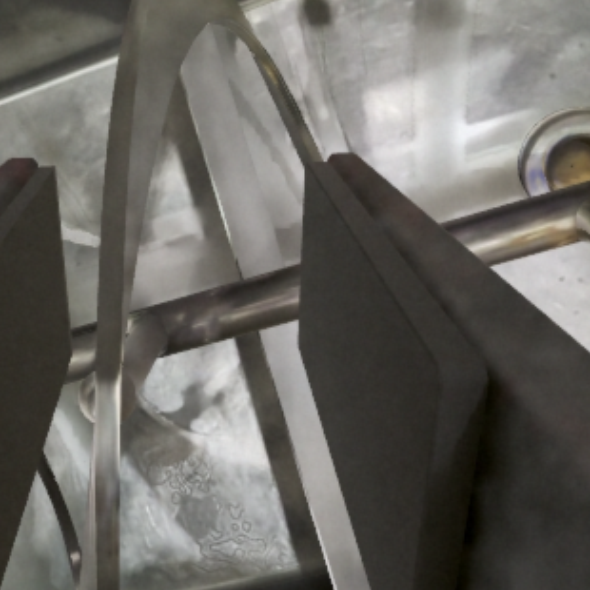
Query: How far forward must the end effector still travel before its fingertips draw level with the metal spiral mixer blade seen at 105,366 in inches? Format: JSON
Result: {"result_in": 4.1}
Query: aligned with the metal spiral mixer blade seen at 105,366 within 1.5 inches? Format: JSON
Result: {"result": false}
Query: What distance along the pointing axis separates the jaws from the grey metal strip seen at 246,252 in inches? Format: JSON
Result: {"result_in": 13.8}
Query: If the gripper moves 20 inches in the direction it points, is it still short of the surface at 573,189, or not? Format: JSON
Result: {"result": false}
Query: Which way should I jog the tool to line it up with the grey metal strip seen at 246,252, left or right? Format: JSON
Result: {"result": "right"}
